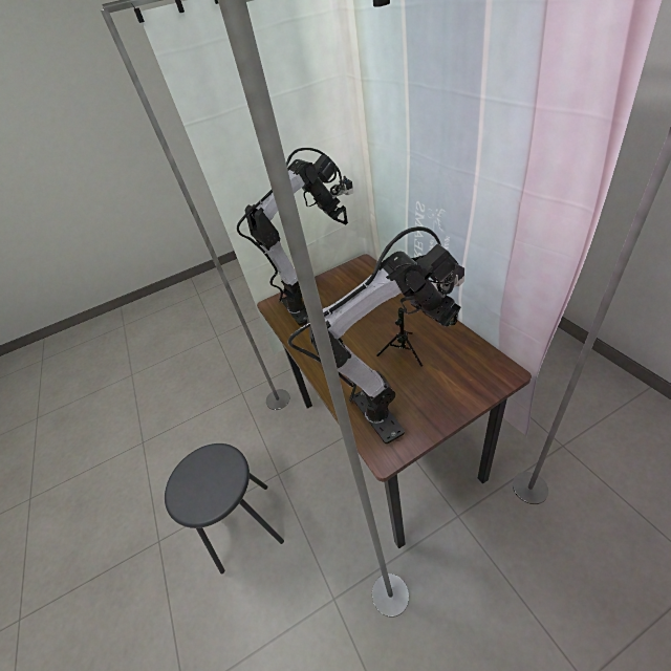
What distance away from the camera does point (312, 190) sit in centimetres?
137.9

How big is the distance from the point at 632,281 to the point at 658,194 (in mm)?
405

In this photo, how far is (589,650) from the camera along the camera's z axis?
1.296 meters

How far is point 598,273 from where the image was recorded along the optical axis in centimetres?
192.8

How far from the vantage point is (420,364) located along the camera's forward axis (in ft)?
4.286

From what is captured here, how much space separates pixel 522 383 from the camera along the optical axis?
1.202 metres

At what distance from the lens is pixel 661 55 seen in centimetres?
135.0

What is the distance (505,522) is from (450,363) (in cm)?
80.7

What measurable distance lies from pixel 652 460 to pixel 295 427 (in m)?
1.637

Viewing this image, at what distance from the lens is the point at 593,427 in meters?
1.835

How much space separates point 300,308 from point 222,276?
0.360 metres

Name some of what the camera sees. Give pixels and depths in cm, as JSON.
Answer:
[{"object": "black mini tripod", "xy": [402, 336], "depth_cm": 130.3}]

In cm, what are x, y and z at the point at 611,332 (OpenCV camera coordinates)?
(141.4, -1.3, 200.7)

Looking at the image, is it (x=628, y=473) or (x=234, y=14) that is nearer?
(x=234, y=14)

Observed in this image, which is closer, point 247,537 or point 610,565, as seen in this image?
point 610,565

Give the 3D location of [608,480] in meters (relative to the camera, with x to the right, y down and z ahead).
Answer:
(1.155, 0.614, 1.658)

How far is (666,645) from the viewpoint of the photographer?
1.275 m

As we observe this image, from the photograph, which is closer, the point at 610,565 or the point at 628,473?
the point at 610,565
